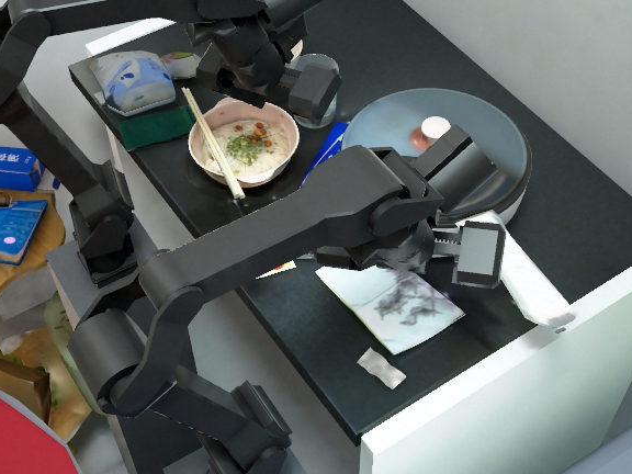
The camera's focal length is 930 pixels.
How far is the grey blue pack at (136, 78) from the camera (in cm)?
148.8
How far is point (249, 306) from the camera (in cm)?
124.8
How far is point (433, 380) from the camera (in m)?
1.133
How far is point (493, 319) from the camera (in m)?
1.183
